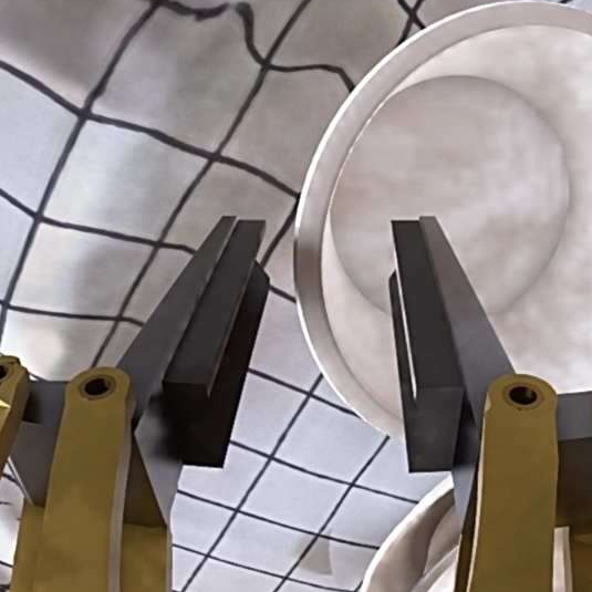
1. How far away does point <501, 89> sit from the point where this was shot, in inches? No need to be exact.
I'd say 8 in.
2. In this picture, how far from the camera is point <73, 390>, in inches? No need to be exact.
Around 3 in.
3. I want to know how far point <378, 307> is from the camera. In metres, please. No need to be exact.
Close to 0.23 m.
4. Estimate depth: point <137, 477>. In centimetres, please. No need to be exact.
The depth is 8 cm.
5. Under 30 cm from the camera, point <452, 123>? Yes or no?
yes
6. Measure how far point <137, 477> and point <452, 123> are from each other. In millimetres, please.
Roughly 178 mm.
